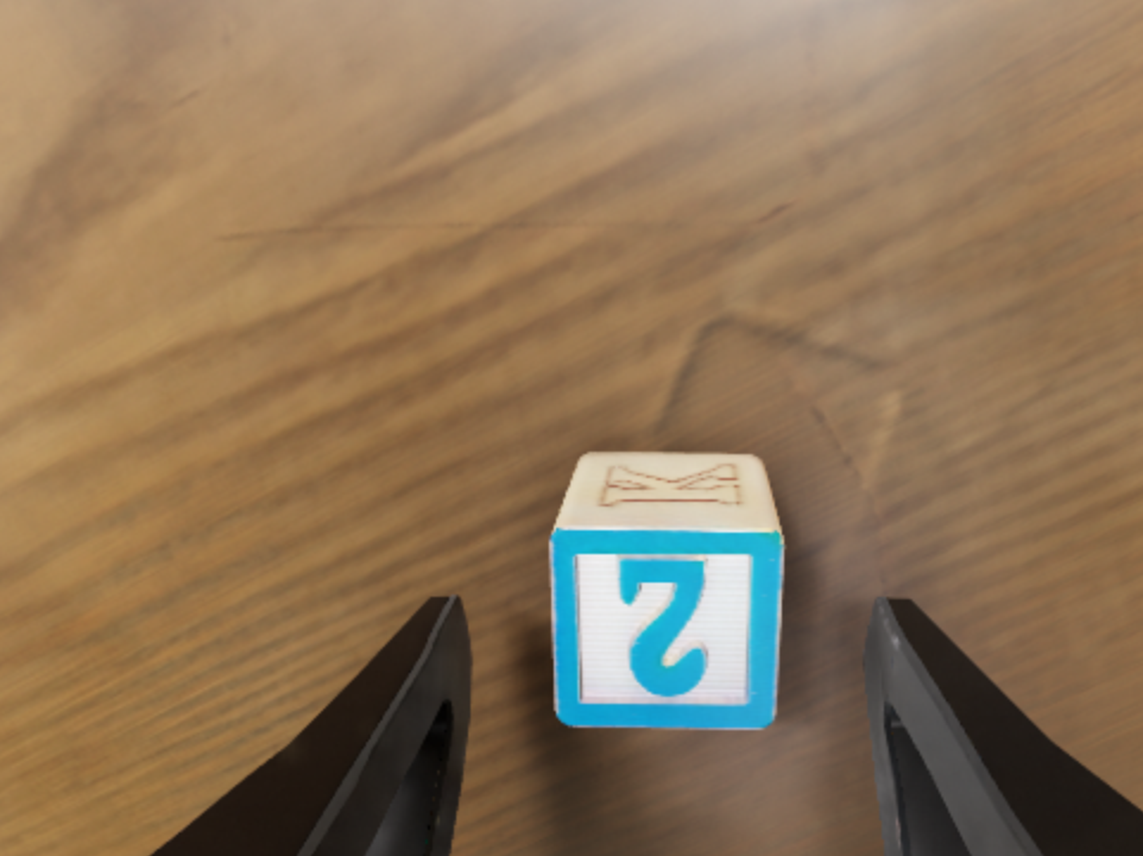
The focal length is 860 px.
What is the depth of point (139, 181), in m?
0.127
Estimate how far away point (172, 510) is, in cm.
14.1
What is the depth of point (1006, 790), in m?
0.079
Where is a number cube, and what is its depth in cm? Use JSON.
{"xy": [628, 607], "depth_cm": 11.3}
